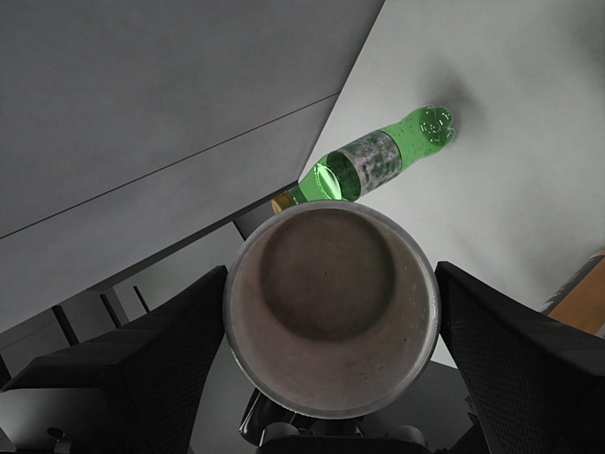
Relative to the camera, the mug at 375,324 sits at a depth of 178 millimetres.
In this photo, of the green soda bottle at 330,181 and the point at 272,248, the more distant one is the green soda bottle at 330,181.
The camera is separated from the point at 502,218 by 355 millimetres.
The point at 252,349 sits 123 millimetres from the camera.
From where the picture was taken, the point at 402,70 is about 373 millimetres away.
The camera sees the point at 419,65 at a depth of 350 millimetres.
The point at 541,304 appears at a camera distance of 369 millimetres.
